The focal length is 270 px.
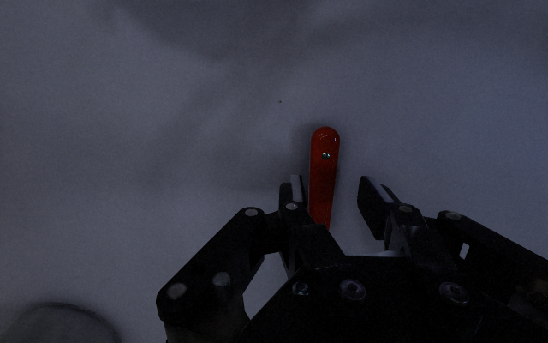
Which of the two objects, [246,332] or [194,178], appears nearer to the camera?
[246,332]

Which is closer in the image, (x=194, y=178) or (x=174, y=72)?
(x=174, y=72)

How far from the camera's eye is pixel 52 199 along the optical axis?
0.622ft

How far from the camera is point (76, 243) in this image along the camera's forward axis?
0.203 m

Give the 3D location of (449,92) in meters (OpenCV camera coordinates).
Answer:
(0.104, -0.047, 0.161)

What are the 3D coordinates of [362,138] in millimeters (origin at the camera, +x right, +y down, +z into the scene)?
(56, -21, 172)

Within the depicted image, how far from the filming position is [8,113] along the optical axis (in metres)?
0.168

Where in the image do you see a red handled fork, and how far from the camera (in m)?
(323,209), 0.175 m

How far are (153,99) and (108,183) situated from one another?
0.069 m

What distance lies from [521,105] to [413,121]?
0.211 ft

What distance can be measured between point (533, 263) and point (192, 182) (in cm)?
17.2

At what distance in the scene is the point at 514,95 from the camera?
162 mm

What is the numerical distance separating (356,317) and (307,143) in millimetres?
122

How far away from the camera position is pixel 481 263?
10.2cm

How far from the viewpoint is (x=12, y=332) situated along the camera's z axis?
0.199m

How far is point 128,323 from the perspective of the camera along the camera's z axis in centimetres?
23.3

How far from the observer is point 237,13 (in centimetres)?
14.7

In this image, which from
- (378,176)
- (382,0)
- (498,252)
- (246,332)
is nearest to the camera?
(246,332)
